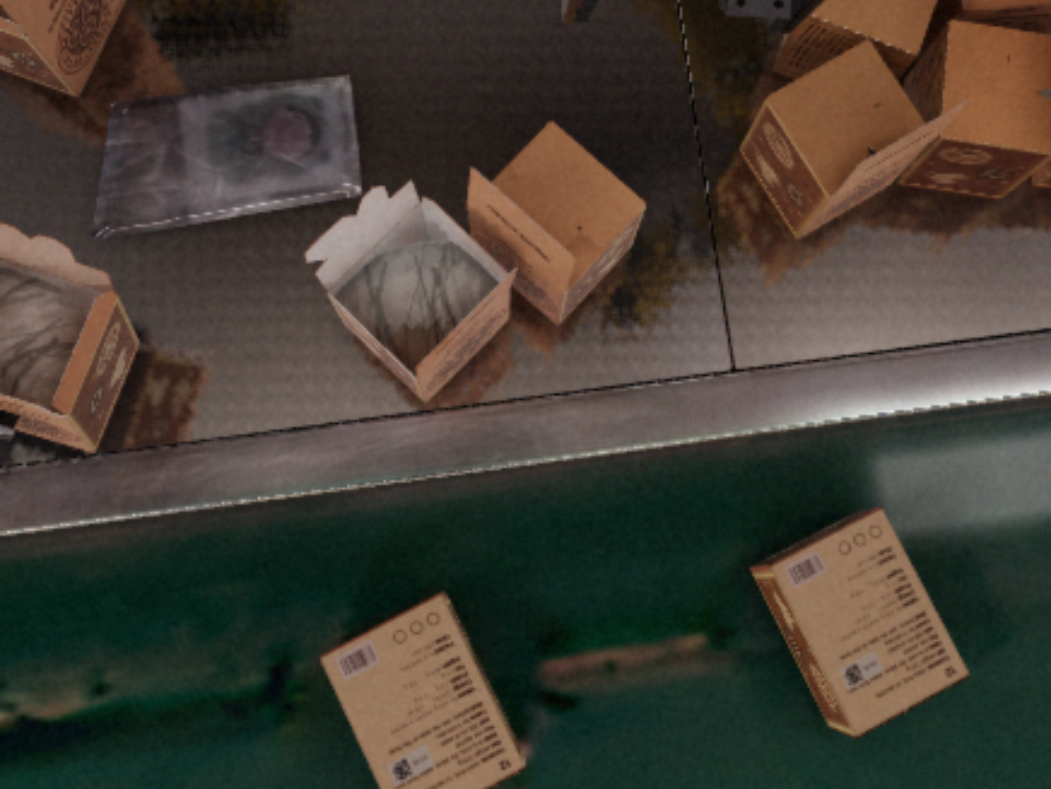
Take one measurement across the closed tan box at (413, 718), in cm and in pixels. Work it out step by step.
Real span: about 7.5 cm
Endpoints: (360, 745), (488, 681)
Span in the image = sqrt((488 - 360)^2 + (745 - 681)^2) = 143 px
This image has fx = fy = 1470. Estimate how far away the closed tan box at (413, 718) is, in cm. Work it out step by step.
Depth = focal length * real span / span in the image = 1470 * 7.5 / 143 = 77.1 cm
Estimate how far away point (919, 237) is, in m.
0.945
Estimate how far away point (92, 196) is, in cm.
91.2
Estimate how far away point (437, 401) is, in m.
0.898
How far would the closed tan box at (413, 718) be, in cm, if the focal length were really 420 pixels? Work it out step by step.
Depth = focal length * real span / span in the image = 420 * 7.5 / 143 = 22.0 cm
